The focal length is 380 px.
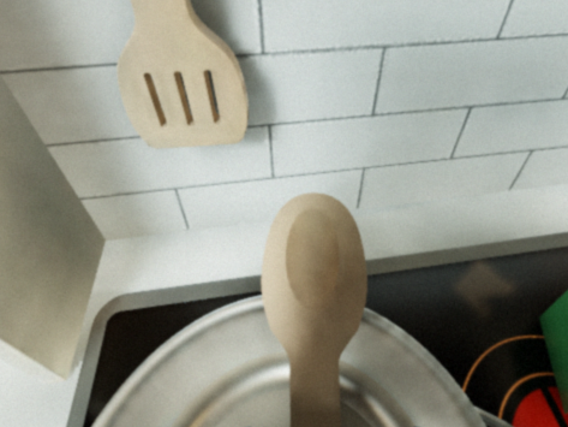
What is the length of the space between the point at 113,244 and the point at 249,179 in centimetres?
8.8

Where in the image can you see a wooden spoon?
(320, 225)

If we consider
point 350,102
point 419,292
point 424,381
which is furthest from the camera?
point 419,292

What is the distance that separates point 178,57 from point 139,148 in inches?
2.80

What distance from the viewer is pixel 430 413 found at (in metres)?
0.148

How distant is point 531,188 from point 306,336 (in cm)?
18.9

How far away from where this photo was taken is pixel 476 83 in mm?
160

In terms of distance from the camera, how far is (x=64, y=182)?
7.31 inches

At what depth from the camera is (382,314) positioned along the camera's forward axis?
197 millimetres

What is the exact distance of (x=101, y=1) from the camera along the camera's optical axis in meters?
0.118

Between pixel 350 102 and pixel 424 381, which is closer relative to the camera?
pixel 424 381

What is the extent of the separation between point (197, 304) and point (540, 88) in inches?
7.78

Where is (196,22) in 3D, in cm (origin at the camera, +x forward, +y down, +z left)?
(10.7, -6.0, 2.6)

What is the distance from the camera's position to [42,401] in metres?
0.192

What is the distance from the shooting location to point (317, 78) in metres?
0.151

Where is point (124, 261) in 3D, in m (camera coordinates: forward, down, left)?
(0.225, 0.019, 0.084)

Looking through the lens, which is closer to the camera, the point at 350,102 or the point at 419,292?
the point at 350,102

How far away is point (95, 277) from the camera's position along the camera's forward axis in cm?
22.0
